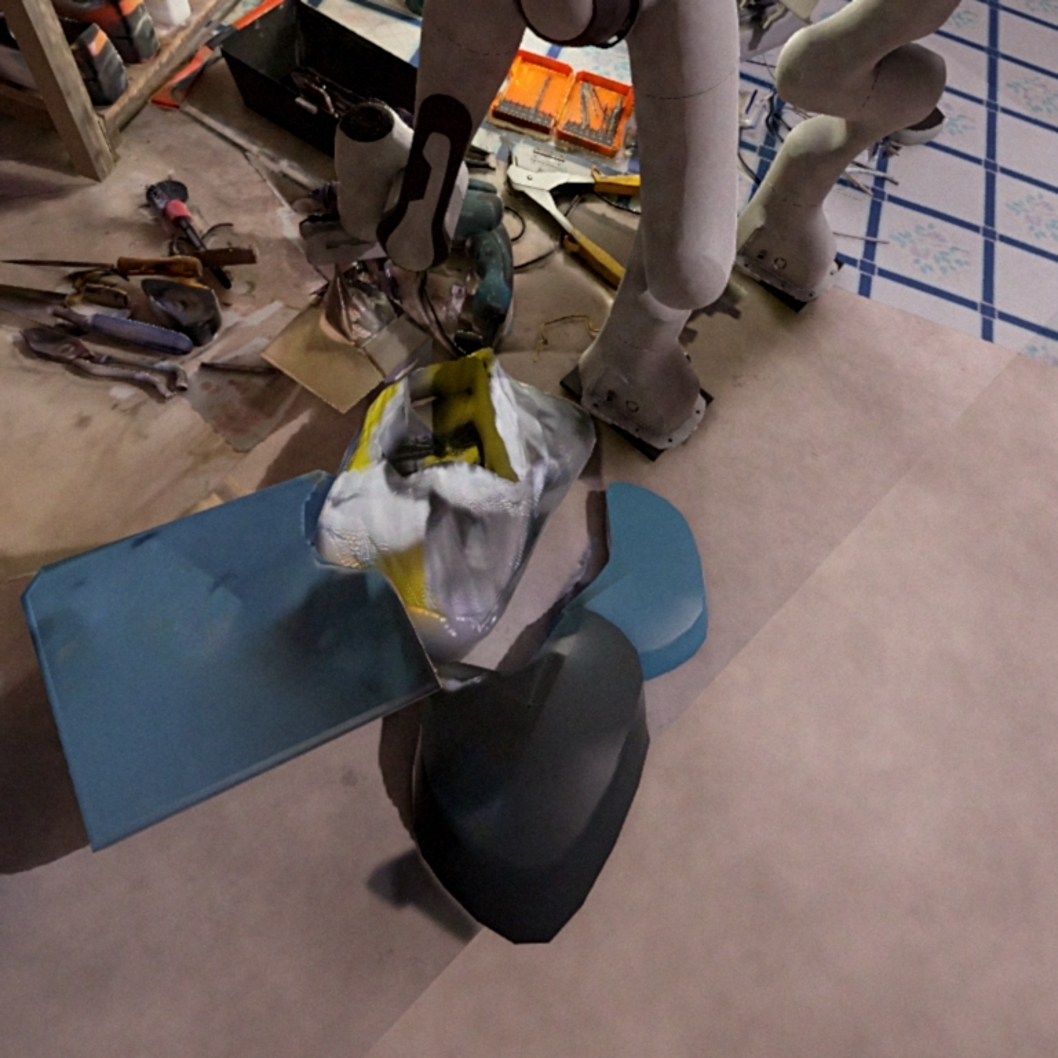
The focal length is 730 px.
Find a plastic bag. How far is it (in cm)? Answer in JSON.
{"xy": [478, 442], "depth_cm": 106.1}
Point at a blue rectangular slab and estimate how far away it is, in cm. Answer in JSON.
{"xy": [170, 728], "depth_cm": 79.5}
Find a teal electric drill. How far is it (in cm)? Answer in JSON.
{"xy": [492, 307], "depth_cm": 120.2}
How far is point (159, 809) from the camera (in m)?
0.761
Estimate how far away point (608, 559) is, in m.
1.083
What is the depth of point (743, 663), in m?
1.051
